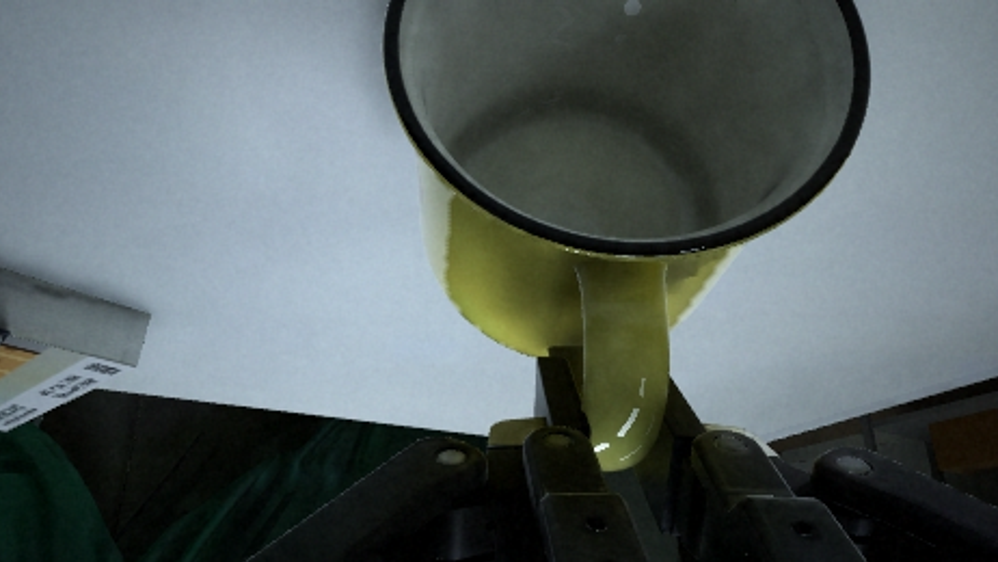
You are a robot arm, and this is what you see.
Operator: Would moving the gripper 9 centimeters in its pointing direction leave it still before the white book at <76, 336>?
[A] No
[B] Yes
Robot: B
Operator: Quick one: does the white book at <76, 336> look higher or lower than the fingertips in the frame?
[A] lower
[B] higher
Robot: B
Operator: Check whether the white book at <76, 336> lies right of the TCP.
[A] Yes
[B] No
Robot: B
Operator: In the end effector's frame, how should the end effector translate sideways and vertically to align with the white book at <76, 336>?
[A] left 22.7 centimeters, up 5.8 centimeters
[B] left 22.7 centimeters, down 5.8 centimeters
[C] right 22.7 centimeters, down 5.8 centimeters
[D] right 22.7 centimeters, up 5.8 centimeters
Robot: B
